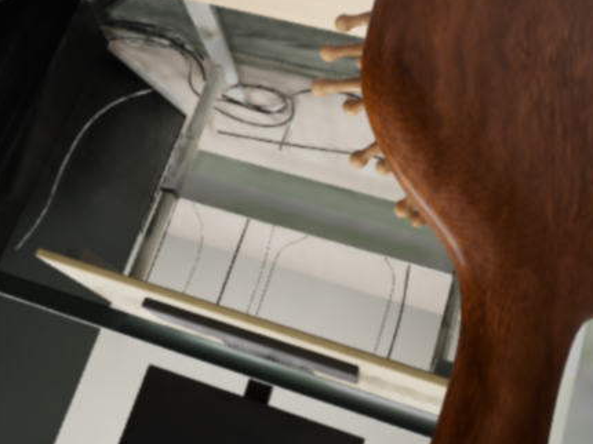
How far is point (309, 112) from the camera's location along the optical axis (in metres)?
1.976

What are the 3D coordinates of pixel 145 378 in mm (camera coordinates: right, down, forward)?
(-362, 374, 1686)

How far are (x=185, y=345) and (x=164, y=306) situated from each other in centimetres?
42.7

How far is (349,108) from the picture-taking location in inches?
5.23

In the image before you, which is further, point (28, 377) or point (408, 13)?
point (28, 377)

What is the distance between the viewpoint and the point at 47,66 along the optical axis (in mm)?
1713

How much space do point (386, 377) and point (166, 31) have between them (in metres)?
1.024

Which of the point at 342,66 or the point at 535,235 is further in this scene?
the point at 342,66

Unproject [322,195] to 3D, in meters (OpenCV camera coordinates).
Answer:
(0.061, -0.065, 1.703)

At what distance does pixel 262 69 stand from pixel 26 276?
813 millimetres

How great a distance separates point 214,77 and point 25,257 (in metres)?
0.672

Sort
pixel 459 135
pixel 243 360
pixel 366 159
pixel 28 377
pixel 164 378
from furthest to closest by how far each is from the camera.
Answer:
pixel 28 377 > pixel 164 378 > pixel 243 360 > pixel 366 159 > pixel 459 135

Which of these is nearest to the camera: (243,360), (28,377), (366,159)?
(366,159)

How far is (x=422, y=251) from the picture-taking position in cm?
162.9

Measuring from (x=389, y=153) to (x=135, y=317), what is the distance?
36.11 inches

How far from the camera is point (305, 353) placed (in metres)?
1.318

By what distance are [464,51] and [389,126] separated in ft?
0.054

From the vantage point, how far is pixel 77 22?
1.762m

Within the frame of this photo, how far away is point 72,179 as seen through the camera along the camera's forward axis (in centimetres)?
189.8

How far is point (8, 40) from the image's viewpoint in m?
1.587

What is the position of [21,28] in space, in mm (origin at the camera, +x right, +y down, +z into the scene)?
(-641, -451, 1614)

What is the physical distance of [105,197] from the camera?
1.996m
